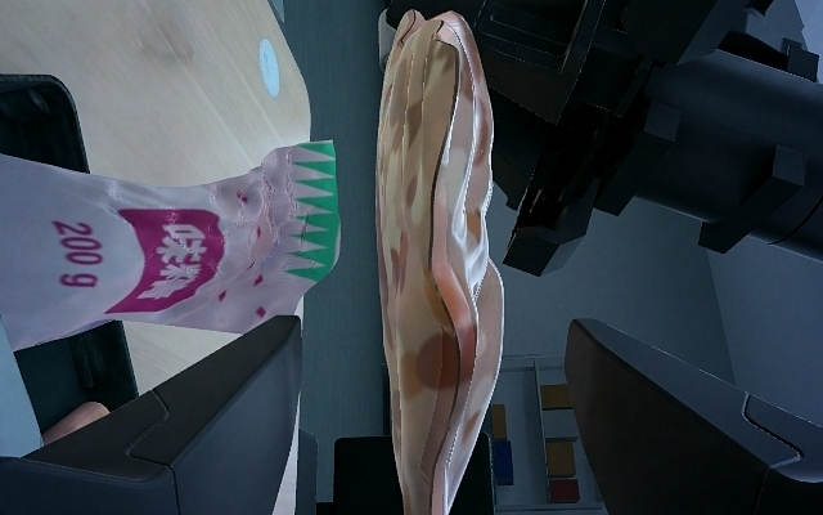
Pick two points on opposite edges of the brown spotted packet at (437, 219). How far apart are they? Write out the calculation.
True size ~ 8.6 cm
Edge pixels: (425, 19), (454, 498)
Size in pixels = sqrt((454 - 425)**2 + (498 - 19)**2) = 480 px
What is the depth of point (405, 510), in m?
0.120
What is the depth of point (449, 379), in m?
0.100
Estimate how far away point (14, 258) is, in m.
0.357
